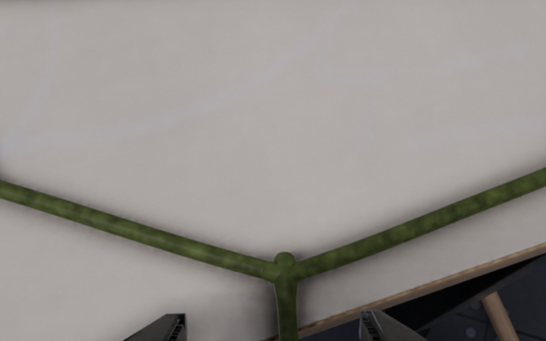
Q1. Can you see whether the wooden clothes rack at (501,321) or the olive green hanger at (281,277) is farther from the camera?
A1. It's the wooden clothes rack.

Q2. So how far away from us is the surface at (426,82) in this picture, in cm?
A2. The surface at (426,82) sits about 14.5 cm away.

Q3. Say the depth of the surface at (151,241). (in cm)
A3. I'd estimate 12.5 cm.

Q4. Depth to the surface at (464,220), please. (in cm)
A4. Its depth is about 13.1 cm.

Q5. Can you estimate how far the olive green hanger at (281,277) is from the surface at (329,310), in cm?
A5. About 1.4 cm.

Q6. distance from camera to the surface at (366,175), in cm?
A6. About 13.5 cm from the camera.

